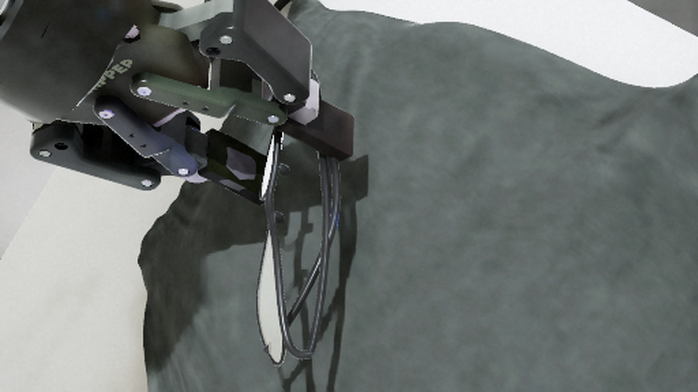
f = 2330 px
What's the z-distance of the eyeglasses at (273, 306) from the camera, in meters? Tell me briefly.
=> It's 0.975 meters away.
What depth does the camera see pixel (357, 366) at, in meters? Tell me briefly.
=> It's roughly 0.999 meters from the lens.
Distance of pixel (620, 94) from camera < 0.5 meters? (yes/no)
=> no
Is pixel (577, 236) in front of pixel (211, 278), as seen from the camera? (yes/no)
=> yes
